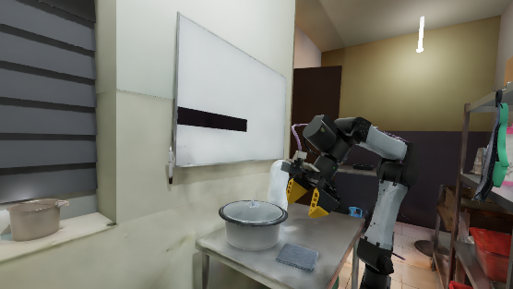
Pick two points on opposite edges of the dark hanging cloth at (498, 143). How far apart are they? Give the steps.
Physical span ≈ 36.3 cm
Opposite edges: (486, 198), (507, 106)
Span in pixels = √((507 - 486)² + (198 - 106)²) = 94 px
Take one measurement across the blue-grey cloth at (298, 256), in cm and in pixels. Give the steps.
Physical span ≈ 14.1 cm
Opposite edges: (279, 251), (316, 262)
Span in pixels = √((316 - 279)² + (262 - 251)²) = 39 px
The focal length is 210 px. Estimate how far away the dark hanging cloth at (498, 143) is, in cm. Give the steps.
Depth = focal length × physical span / span in pixels = 210 × 36.3 / 94 = 81.1 cm
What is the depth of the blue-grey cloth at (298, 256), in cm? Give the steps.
Depth = focal length × physical span / span in pixels = 210 × 14.1 / 39 = 75.9 cm
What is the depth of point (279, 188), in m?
1.10
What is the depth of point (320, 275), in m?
0.70
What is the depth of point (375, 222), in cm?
63.2
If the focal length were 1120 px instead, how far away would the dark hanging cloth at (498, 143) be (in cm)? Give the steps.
Depth = focal length × physical span / span in pixels = 1120 × 36.3 / 94 = 432.5 cm
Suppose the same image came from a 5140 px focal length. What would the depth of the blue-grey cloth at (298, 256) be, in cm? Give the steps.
Depth = focal length × physical span / span in pixels = 5140 × 14.1 / 39 = 1858.3 cm
